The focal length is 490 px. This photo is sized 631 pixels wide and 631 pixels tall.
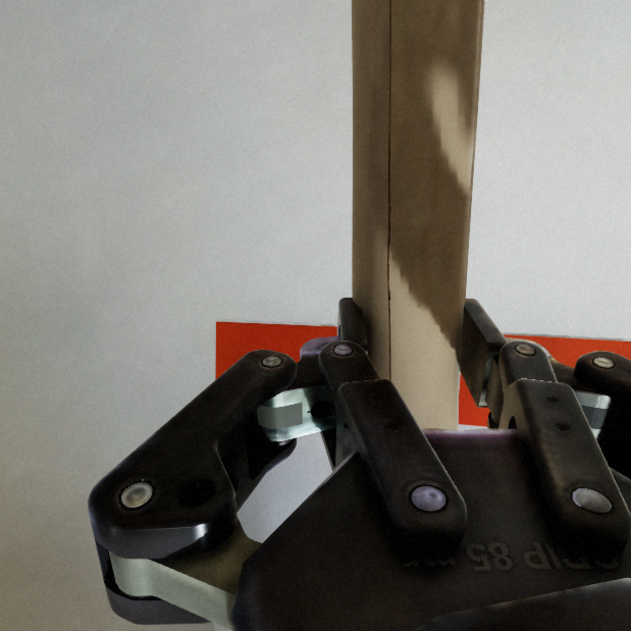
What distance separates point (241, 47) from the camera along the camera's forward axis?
0.705 metres

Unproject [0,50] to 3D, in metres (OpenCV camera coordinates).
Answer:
(-0.533, -0.449, 0.847)

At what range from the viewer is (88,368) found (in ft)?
2.794

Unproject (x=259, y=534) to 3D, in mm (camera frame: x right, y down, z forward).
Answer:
(-87, 345, 770)

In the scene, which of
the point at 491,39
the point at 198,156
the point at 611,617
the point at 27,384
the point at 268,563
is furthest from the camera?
the point at 27,384

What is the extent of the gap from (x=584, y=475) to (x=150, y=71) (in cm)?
84.2

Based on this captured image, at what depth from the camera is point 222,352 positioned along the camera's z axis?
76.0 cm

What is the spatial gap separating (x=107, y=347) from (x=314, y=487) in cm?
41.7

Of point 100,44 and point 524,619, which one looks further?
point 100,44

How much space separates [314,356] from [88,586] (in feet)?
3.249

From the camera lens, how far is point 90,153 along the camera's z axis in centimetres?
80.8

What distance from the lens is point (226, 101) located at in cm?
72.1

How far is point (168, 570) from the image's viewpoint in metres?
0.079

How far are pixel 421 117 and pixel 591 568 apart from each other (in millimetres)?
117

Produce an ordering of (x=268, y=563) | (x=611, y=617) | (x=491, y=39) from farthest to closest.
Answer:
(x=491, y=39) > (x=268, y=563) > (x=611, y=617)

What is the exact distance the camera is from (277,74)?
69.1cm

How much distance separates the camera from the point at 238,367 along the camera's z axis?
118 mm

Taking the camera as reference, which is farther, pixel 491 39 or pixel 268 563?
pixel 491 39

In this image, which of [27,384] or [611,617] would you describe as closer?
[611,617]

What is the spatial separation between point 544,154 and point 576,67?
0.104 m

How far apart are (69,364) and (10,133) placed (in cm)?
41.0

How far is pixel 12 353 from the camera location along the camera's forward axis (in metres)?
0.904

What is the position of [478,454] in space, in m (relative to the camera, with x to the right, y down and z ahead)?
(0.032, 0.027, 0.093)
